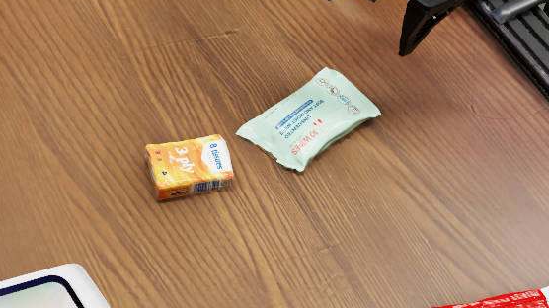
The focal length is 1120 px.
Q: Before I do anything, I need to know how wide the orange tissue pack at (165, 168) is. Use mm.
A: 53
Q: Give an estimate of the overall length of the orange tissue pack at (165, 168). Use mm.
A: 76
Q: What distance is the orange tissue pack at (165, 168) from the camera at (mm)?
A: 1047
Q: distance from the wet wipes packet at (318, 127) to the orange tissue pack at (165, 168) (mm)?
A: 158
